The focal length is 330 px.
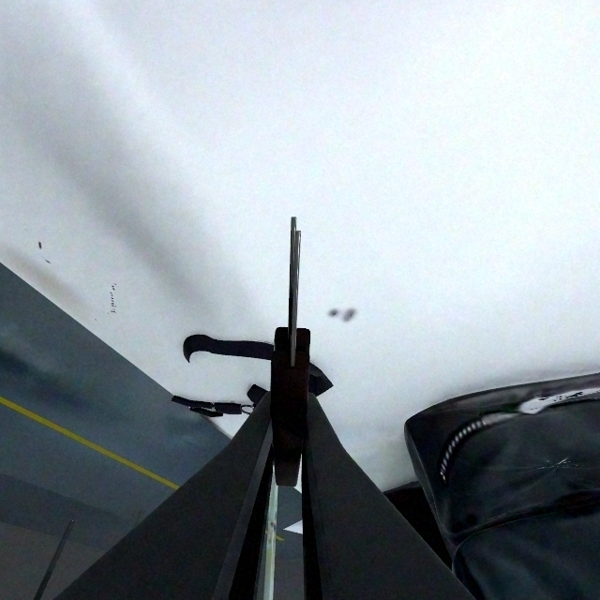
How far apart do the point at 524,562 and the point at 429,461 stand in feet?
0.28

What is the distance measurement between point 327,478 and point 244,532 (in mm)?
17

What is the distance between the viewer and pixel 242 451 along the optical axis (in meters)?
0.07

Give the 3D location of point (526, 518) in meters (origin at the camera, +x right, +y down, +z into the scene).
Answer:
(0.151, 0.146, 0.218)

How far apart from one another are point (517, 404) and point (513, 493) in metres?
0.06

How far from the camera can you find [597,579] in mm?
188

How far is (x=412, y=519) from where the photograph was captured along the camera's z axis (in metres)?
0.37

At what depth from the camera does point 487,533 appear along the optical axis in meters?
0.22

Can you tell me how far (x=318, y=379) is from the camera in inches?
9.79

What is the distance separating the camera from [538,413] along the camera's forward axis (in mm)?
229

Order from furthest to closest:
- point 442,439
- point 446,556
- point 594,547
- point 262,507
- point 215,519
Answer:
point 446,556 > point 442,439 > point 594,547 > point 262,507 > point 215,519

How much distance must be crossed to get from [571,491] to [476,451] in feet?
0.18

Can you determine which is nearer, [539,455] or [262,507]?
[262,507]

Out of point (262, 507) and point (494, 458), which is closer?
point (262, 507)

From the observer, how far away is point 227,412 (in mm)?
292

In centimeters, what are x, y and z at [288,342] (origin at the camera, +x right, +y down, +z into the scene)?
(-0.3, 1.0, 7.8)

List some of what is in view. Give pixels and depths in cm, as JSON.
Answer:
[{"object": "dark brown thread snips", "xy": [289, 386], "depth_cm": 7.7}, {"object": "black strap", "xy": [231, 346], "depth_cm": 23.5}]

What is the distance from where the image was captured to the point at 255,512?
85 mm
